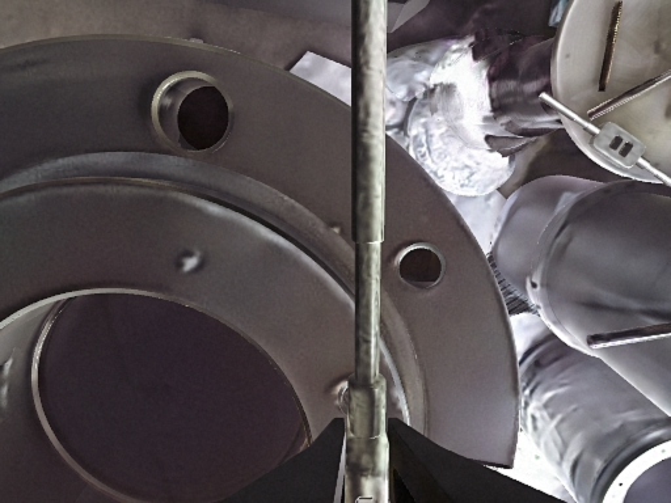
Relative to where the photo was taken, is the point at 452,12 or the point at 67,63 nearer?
the point at 67,63

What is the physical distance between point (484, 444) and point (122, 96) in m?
0.178

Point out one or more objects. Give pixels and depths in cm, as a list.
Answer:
- silver adjustable tap wrench (631, 152): 46.5 cm
- small tap (611, 43): 45.1 cm
- long silver tap wrench (371, 118): 11.8 cm

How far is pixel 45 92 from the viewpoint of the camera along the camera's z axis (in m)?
0.158

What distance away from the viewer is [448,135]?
1.009m

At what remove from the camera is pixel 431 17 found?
1039mm

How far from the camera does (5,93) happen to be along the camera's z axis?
0.158 m

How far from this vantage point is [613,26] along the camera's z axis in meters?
0.448

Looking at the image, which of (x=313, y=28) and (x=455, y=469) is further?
(x=313, y=28)

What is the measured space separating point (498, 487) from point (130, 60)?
155mm

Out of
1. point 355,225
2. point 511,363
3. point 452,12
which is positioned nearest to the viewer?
point 355,225

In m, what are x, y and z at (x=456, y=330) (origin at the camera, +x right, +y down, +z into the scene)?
(0.043, 0.028, 0.177)

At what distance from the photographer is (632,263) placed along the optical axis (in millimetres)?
648

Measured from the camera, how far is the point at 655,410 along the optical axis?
90.3 cm

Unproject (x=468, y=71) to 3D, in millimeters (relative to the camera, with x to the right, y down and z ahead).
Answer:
(251, -341, 937)

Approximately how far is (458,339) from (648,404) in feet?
3.128

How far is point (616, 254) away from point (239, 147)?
2.203ft

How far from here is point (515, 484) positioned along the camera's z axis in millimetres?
82
